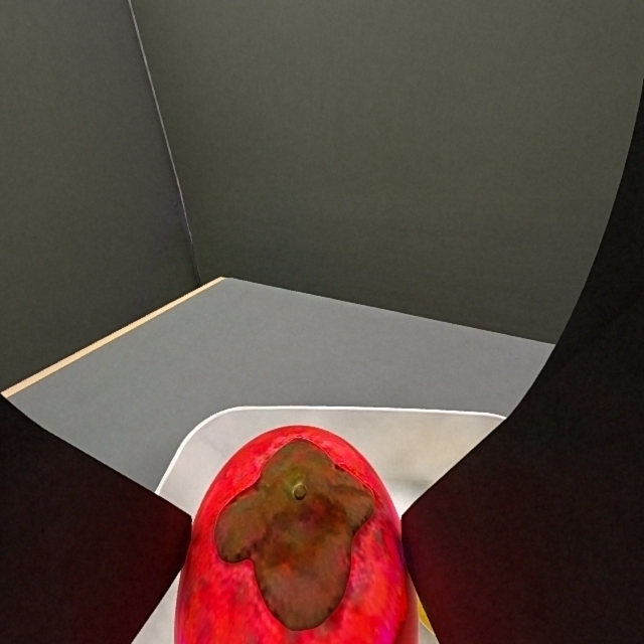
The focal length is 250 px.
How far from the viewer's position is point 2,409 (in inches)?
1.35

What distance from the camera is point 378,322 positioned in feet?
1.646

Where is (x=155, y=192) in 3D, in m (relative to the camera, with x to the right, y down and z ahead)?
(-0.870, -0.676, 1.309)

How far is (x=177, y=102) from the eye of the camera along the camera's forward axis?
1131 millimetres

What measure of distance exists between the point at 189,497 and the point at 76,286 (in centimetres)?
133.1

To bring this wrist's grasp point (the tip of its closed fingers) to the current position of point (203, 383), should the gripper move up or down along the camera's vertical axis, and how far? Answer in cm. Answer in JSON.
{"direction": "down", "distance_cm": 2.2}

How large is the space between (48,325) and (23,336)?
8.0 cm

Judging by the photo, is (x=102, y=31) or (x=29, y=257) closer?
(x=29, y=257)

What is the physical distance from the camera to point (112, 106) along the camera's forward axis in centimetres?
106.8

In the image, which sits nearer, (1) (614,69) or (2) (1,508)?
(2) (1,508)

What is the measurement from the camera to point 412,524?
2.75 inches

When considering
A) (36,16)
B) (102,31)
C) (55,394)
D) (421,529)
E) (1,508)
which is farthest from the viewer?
(102,31)

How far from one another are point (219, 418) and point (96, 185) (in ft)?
4.583

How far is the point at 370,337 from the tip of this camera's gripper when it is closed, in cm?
39.4

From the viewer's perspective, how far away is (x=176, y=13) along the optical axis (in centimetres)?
96.4

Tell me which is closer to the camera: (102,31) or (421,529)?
(421,529)

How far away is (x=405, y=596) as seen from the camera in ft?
0.224

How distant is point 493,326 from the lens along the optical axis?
3.704 feet

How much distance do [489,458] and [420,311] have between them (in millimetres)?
1264

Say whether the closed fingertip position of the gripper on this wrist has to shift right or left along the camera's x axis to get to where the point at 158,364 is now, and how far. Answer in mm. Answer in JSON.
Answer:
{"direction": "left", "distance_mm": 248}

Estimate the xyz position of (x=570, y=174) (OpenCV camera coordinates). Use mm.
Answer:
(794, -472, 802)

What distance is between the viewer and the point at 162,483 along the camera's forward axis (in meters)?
0.163

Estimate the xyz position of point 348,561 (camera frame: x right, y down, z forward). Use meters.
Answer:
(0.007, 0.064, 0.067)

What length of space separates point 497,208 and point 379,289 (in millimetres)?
541

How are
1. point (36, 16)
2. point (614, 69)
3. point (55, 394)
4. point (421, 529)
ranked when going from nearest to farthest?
point (421, 529)
point (55, 394)
point (614, 69)
point (36, 16)

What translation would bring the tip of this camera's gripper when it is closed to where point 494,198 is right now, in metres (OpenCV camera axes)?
(0.629, -0.510, 0.821)

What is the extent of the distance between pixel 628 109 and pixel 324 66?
918mm
